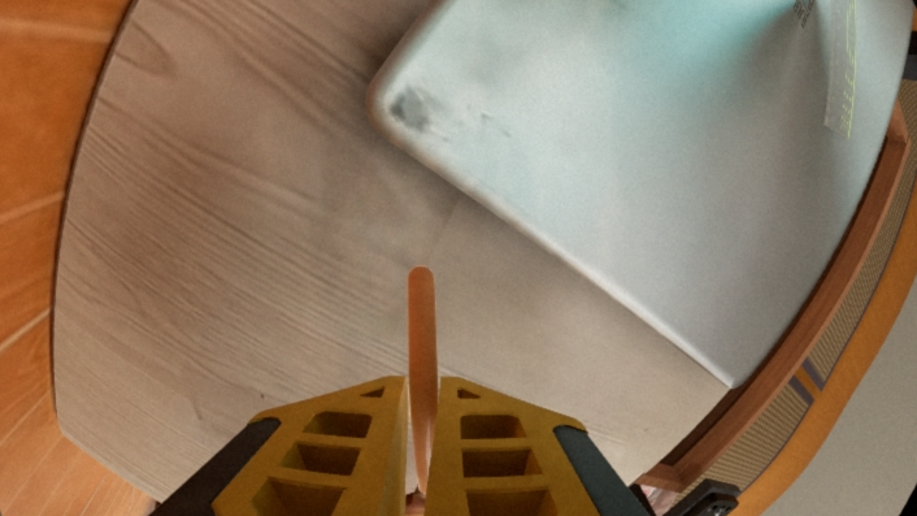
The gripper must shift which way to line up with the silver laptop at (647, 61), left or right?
right
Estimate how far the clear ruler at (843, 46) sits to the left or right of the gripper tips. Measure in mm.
207 millimeters right
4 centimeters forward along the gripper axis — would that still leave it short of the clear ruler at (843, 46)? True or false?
true
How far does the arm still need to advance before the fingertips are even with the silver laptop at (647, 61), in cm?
5.8 centimeters
